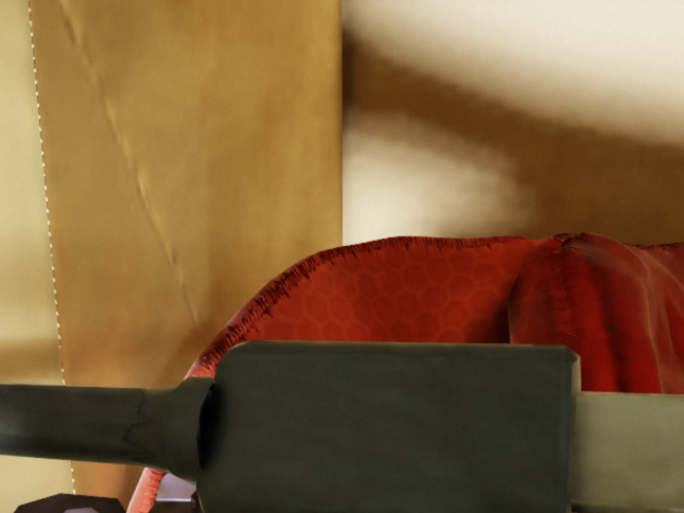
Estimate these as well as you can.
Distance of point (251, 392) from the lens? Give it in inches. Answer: 2.9 inches.
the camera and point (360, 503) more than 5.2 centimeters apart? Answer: Yep.
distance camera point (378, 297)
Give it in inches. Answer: 7.2 inches.
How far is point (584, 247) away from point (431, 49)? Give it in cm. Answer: 19.0 centimeters.
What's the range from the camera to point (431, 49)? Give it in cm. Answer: 36.1 centimeters.
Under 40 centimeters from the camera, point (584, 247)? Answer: Yep.
